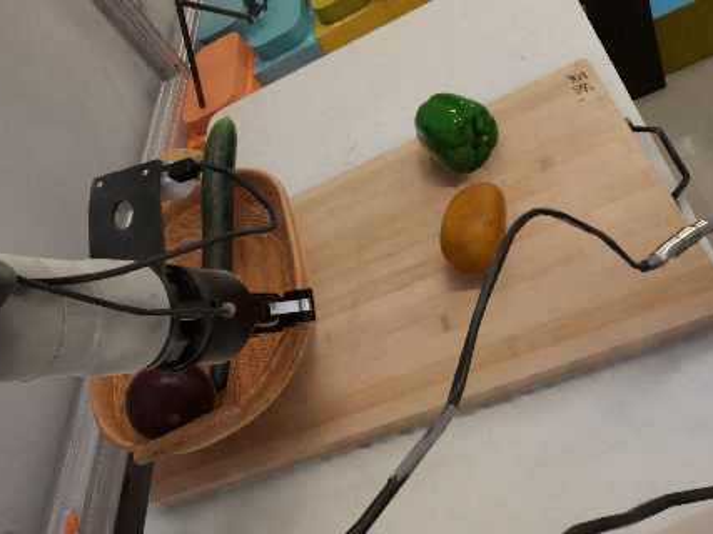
Prompt: What's the difference between how far the light stand at (254, 7) is and how far the green bell pepper at (458, 120) is from the camera? Measure in cm.
Response: 67.3

Prompt: Which is farther from the spot the photo was taken from, the spot at (39, 306) or the yellow-brown potato at (465, 252)?
Response: yellow-brown potato at (465, 252)

Prompt: Distance of the spot at (293, 97) from the lens? Measure in cm.
Response: 104.9

Prompt: If you measured straight from the green bell pepper at (458, 120) to the light stand at (254, 7) with a ruler, what would you get? Measure in cm.
Response: 83.5

Prompt: I'd like the distance from the camera to the spot at (703, 206). Measure in cm.
Response: 121.6

Prompt: is the spot at (565, 292) closer than 100 cm to the camera
Response: Yes

Prompt: Please report the distance between the lens and the spot at (254, 146). Measure in cm.
Response: 102.1

